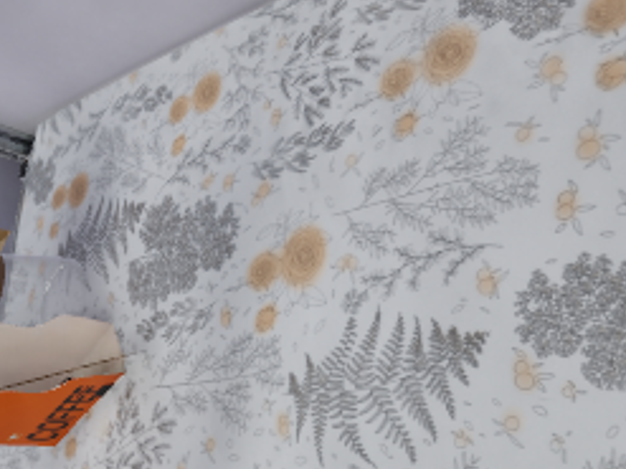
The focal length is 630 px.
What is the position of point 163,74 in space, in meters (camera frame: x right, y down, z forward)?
(-0.145, -0.157, 0.668)

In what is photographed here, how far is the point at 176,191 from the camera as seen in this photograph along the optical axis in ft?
1.991

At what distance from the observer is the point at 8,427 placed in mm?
577

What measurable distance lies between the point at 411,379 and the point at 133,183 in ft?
1.280

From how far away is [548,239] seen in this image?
34.7 cm

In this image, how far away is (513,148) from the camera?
0.378m

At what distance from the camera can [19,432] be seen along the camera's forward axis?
1.937 feet

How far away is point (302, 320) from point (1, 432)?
31.5cm

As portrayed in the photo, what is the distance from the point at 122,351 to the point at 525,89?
0.420 metres

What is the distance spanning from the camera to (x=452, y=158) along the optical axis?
0.407 meters

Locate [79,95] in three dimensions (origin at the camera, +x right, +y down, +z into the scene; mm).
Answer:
(-261, -156, 772)

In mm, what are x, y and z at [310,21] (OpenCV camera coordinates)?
(1, -172, 538)

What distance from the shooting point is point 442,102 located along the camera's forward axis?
0.424 metres

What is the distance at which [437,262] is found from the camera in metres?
0.393

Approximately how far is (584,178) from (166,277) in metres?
0.375

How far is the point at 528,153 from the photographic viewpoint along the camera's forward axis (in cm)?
37.0

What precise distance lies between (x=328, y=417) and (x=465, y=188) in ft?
0.575

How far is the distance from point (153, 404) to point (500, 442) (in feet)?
1.056
